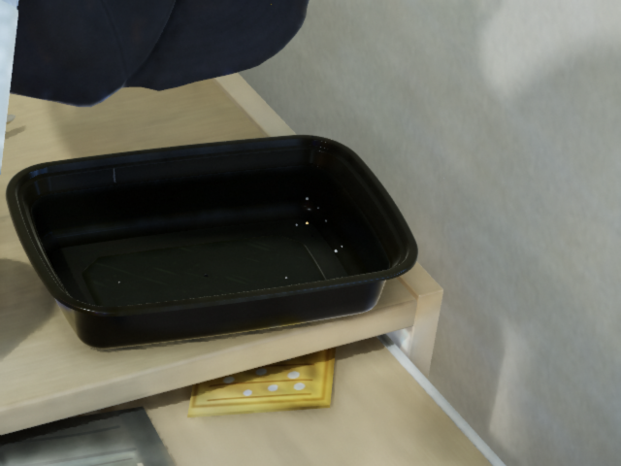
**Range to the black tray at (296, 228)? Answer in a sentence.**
Its depth is about 1.50 meters.

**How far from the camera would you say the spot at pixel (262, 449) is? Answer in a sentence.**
The spot at pixel (262, 449) sits about 1.39 meters away.

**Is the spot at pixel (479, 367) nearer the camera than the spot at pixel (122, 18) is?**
no

